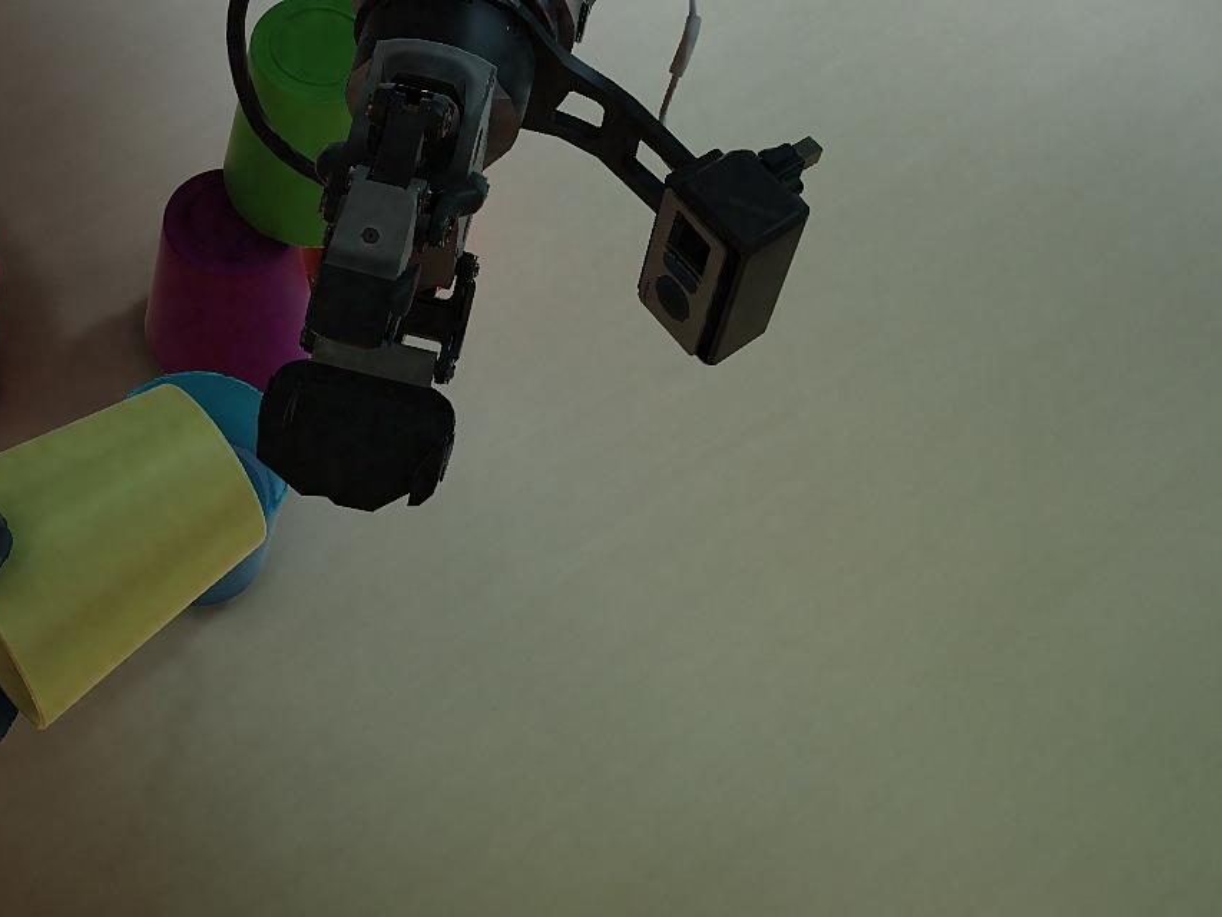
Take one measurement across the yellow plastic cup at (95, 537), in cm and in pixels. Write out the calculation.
Real span ≈ 6.2 cm
Endpoints: (30, 439), (157, 630)
Apparent span = √((157 - 30)² + (630 - 439)²) = 229 px
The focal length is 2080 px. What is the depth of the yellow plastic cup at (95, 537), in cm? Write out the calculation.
Depth = focal length · real span / apparent span = 2080 · 6.2 / 229 = 56.3 cm
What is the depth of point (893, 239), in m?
0.976
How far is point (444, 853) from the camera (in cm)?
81.3
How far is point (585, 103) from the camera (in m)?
0.996
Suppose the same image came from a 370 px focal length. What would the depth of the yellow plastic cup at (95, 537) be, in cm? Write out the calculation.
Depth = focal length · real span / apparent span = 370 · 6.2 / 229 = 10.0 cm
